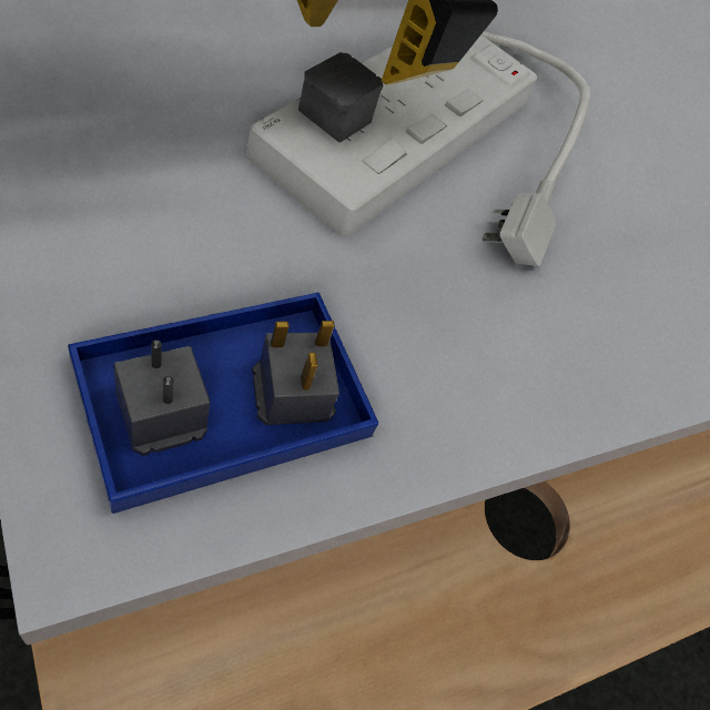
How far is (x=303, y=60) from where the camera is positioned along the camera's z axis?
1.747 feet

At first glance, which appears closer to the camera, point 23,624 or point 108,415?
point 23,624

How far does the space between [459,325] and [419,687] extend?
197 mm

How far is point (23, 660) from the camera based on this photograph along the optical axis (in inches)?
33.08

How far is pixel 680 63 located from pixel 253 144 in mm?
410

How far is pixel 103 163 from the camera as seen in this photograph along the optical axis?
17.38 inches

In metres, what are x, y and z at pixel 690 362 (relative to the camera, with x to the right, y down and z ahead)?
(0.208, 0.004, 0.462)

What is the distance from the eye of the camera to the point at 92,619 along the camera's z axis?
0.32m

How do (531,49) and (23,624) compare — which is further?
(531,49)

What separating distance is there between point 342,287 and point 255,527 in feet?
0.50

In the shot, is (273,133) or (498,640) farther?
(273,133)

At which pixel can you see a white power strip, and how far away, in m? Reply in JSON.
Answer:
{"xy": [426, 115], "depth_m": 0.491}

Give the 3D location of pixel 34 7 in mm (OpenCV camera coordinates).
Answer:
(-215, -233, 499)

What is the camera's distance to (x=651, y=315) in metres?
0.48

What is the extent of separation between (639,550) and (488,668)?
0.11 m

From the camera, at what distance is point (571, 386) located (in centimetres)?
43.1

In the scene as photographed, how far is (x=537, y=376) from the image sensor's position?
43.0 centimetres

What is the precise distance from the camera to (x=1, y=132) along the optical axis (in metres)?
0.44
